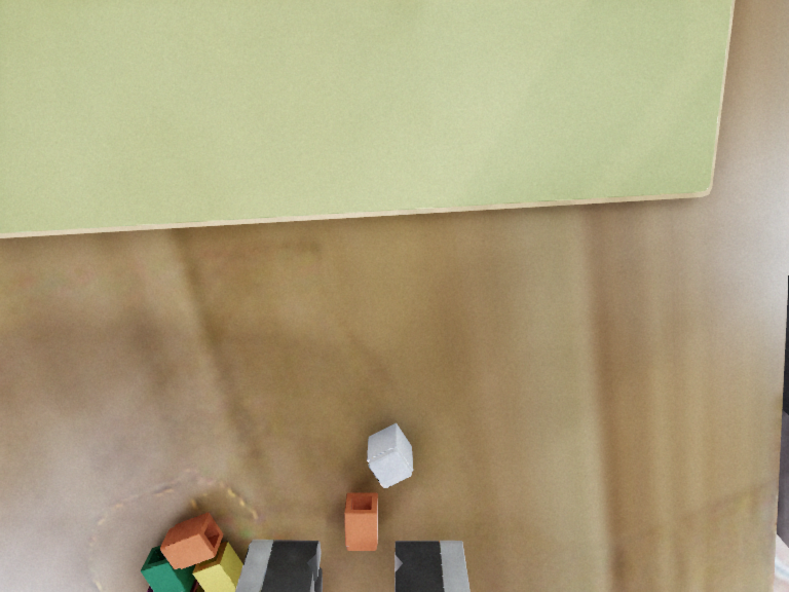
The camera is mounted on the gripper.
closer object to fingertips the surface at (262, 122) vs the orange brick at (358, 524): orange brick at (358, 524)
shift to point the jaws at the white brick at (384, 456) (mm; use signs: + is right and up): [6, 23]
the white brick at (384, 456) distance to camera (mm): 130
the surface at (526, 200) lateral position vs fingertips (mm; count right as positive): 34
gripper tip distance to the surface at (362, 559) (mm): 24
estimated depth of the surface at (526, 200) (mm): 118
